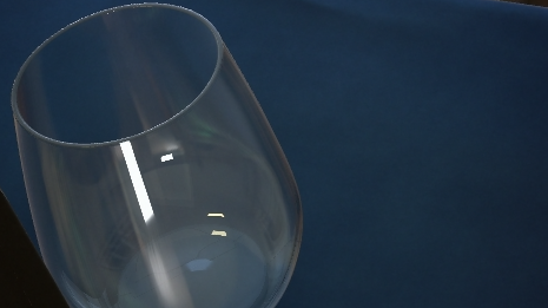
the surface at (397,64) camera distance: 82 centimeters
depth to the surface at (58,296): 19 centimeters
measured depth of the surface at (387,221): 76 centimeters
distance between the surface at (337,178) and the surface at (528,120): 7 centimeters
line length the surface at (533,128) to the surface at (58,296): 60 centimeters
the surface at (533,128) observed depth: 78 centimeters
